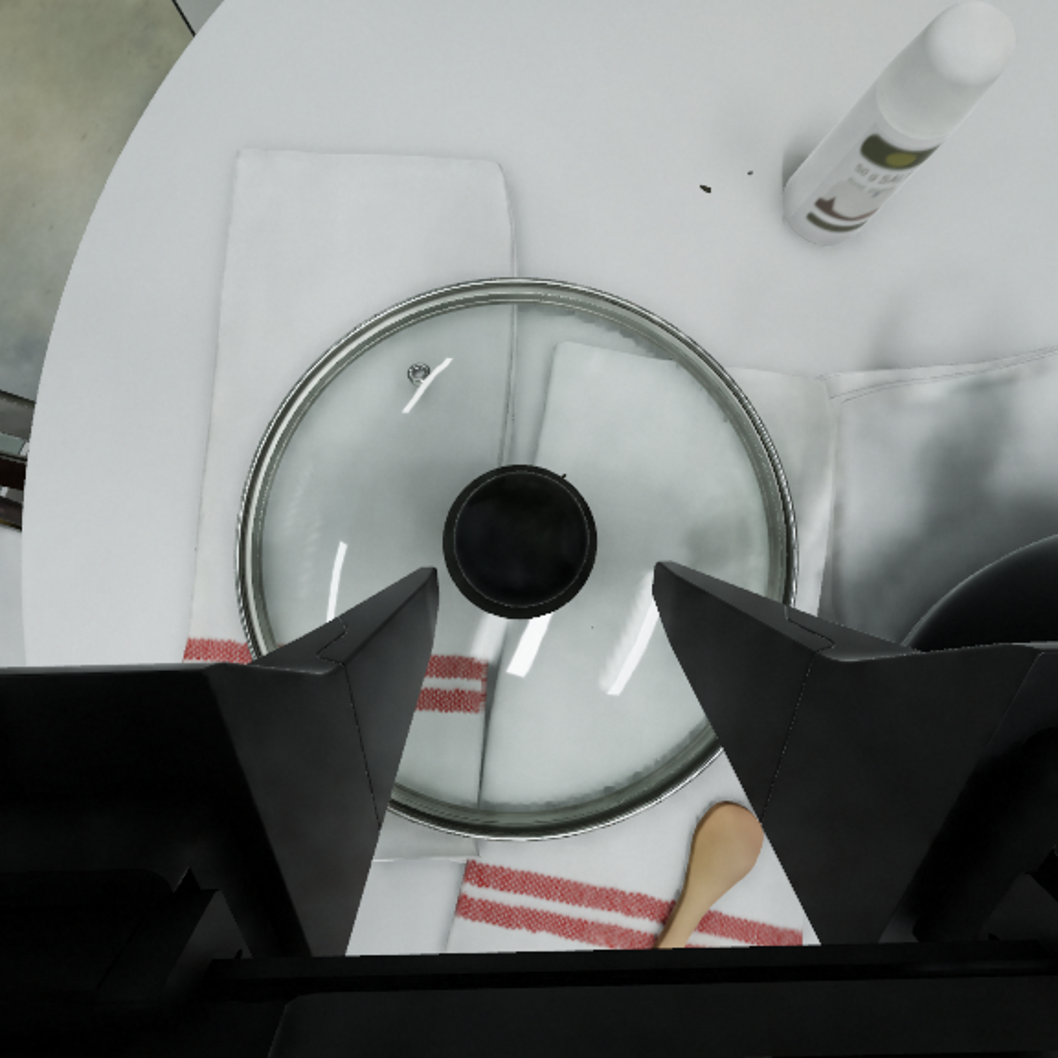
Q: Does the white salt shaker at 957,50 fit in 0.026 meters of space side to side?
A: No
